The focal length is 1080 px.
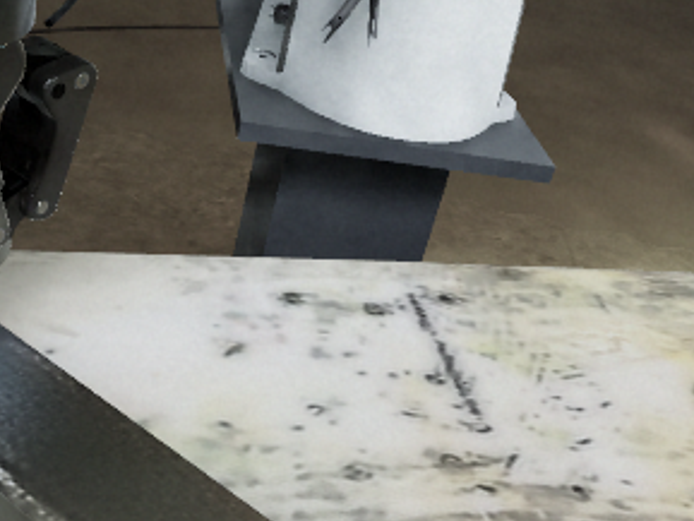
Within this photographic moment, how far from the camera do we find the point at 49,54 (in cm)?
35.9

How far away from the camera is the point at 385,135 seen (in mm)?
645

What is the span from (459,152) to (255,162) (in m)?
0.21

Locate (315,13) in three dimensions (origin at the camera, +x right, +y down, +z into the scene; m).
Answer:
(-0.019, -0.149, 0.642)

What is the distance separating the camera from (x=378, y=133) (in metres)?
0.64

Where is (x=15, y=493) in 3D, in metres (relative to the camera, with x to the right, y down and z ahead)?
(-0.093, 0.065, 0.306)

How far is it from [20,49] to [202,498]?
0.492 feet

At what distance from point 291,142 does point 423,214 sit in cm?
14.8

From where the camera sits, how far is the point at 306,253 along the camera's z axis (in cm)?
74.7

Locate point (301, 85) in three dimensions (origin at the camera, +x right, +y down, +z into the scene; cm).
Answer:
(-2.8, -10.8, 65.7)

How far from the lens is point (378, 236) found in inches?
29.50

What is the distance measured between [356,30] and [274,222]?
0.516 ft

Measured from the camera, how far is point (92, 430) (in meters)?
0.33

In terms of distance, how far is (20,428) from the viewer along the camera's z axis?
1.074 feet

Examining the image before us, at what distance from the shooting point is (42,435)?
12.87 inches

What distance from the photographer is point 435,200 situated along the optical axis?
0.74 meters
